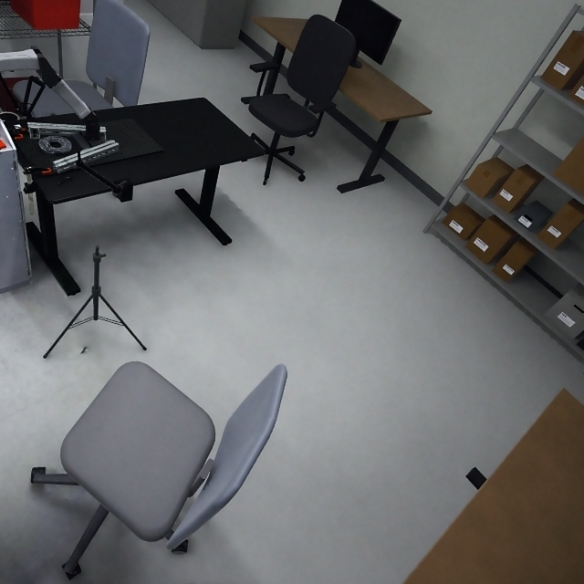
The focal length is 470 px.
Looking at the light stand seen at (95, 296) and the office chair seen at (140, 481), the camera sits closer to the office chair.
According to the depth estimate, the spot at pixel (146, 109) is 9 ft from the camera.
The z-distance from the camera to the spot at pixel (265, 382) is 5 ft.
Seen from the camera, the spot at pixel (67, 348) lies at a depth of 8 ft.
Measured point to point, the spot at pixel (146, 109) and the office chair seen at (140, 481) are 6 ft apart.
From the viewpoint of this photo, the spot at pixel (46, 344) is 7 ft away.
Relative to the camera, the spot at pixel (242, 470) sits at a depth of 4 ft.
